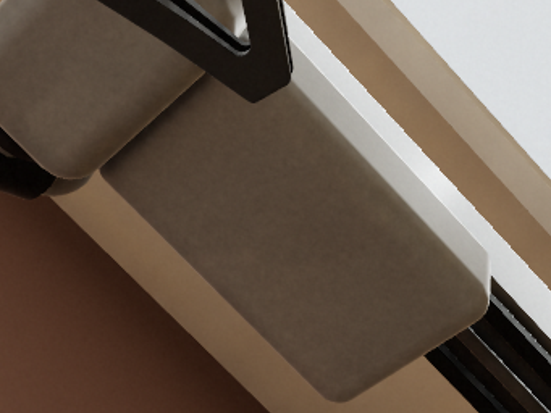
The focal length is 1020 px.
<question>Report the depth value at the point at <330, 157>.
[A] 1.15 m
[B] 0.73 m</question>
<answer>[B] 0.73 m</answer>
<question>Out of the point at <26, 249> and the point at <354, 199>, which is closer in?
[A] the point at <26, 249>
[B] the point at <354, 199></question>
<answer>[B] the point at <354, 199></answer>
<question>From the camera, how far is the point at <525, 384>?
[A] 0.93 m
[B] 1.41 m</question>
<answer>[A] 0.93 m</answer>
